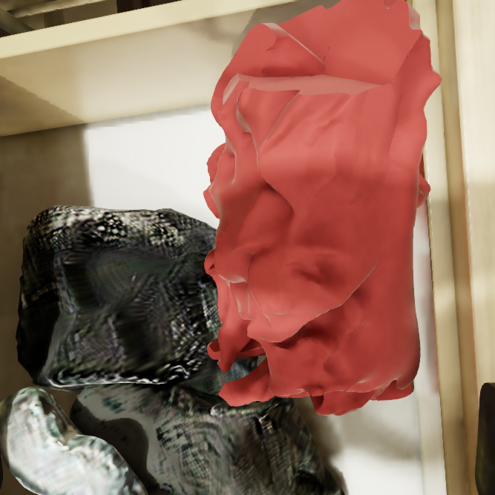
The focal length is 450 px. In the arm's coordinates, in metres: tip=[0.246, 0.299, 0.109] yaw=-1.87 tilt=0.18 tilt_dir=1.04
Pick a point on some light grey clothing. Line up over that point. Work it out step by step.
Light grey clothing: at (61, 459)
Spot straight below the gripper: (309, 311)
Error right in the picture ~ -0.158 m
Error up in the picture ~ -0.103 m
Picture right, in the arm's axes = (cos(yaw), sin(yaw)) = (cos(-1.87), sin(-1.87)) = (-0.295, -0.956)
Picture up, in the arm's axes = (-sin(yaw), cos(yaw)) = (0.956, -0.295)
Move = error right * picture right + error up * picture up = -0.158 * (-0.295, -0.956) + (-0.103) * (0.956, -0.295) = (-0.052, 0.181) m
Target = tip + move = (0.246, 0.299) + (-0.052, 0.181) = (0.194, 0.480) m
Distance to move = sqrt((-0.052)**2 + 0.181**2) = 0.188 m
Lined up already (within 0.02 m)? 0.188 >= 0.02, so no
